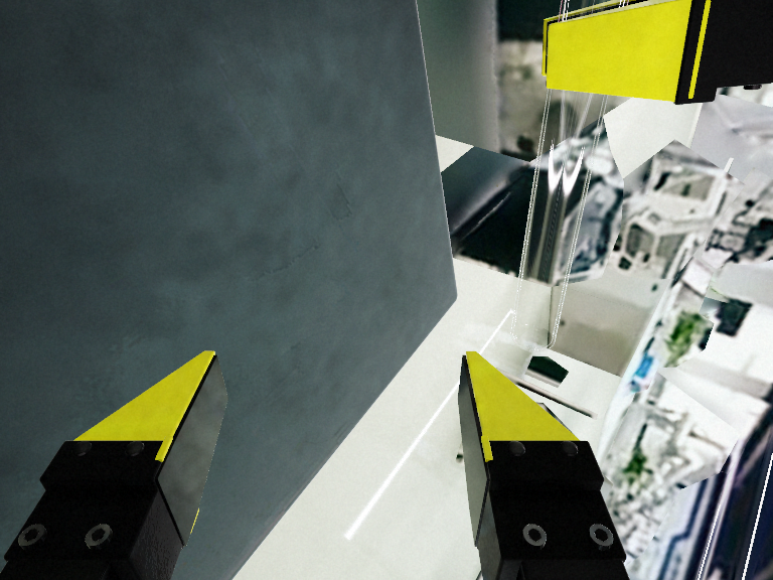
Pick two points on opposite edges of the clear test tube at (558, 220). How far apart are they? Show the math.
Real size ≈ 1.9 cm
Opposite edges: (528, 216), (579, 224)
Apparent size = √((579 - 528)² + (224 - 216)²) = 52 px
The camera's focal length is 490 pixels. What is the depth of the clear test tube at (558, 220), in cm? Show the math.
Depth = focal length · real size / apparent size = 490 · 1.9 / 52 = 17.9 cm
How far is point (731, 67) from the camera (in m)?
0.132
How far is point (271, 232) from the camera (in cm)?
34.8
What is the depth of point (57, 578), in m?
0.086
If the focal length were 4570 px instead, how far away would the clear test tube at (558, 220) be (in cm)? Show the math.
Depth = focal length · real size / apparent size = 4570 · 1.9 / 52 = 167.0 cm
